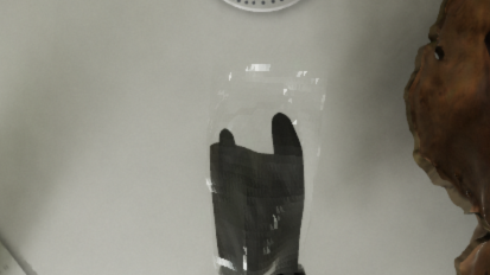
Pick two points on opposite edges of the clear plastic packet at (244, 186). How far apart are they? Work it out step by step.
Actual size ≈ 5.0 cm
Edges: (206, 183), (314, 193)
Size in the image = √((314 − 206)² + (193 − 183)²) = 108 px
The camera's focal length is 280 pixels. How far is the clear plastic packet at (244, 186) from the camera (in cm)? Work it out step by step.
Depth = focal length × actual size / size in the image = 280 × 5.0 / 108 = 13.0 cm
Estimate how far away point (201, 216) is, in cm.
21.6
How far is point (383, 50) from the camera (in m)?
0.207
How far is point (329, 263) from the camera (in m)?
0.218
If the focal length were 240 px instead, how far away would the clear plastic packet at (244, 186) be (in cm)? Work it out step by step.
Depth = focal length × actual size / size in the image = 240 × 5.0 / 108 = 11.1 cm
